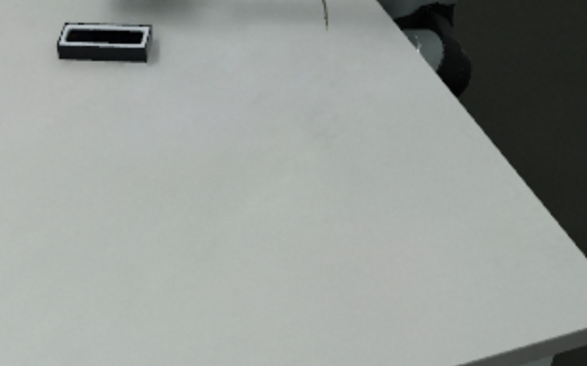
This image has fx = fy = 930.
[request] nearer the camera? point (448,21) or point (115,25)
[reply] Point (115,25)
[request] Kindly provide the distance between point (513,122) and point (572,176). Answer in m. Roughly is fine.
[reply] 0.2 m
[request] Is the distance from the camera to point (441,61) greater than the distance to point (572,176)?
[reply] No
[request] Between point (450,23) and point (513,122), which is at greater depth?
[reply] Point (513,122)
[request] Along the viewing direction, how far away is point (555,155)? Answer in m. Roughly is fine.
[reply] 2.1 m
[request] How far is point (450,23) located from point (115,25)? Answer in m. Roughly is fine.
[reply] 0.5 m
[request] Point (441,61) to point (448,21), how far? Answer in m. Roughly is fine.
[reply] 0.1 m
